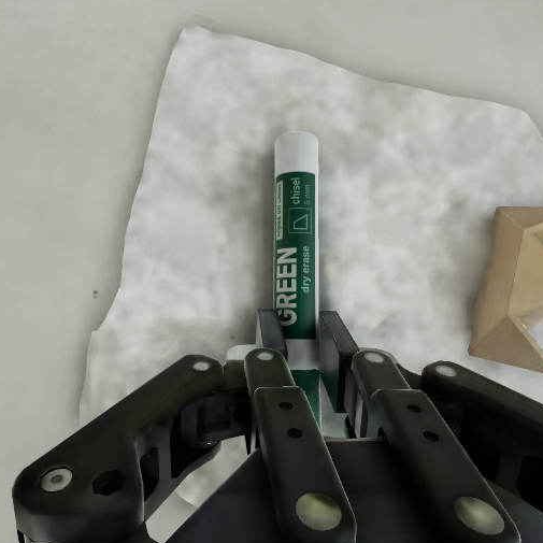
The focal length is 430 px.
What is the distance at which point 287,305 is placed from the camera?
0.525 feet

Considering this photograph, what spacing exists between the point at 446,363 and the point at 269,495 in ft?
0.23

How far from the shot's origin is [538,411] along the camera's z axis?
4.31 inches

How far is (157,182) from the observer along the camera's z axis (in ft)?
0.57

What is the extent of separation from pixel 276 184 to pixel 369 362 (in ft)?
0.26

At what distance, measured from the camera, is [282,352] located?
13.4cm

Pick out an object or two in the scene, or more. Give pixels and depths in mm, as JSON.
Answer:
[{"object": "green marker", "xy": [301, 228], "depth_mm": 163}]

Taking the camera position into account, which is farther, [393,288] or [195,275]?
[393,288]

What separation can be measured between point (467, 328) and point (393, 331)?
0.03 meters

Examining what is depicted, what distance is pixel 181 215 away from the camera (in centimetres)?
16.8

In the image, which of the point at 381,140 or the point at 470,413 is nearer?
the point at 470,413

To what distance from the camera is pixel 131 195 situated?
17.9cm

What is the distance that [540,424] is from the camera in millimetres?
105

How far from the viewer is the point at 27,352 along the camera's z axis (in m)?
0.17

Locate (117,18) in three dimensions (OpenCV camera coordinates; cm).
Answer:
(-7.2, -11.8, 18.8)

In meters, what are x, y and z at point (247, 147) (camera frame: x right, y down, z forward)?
(-0.011, -0.054, 0.184)

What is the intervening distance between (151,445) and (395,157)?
0.487ft

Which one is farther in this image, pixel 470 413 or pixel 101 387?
pixel 101 387
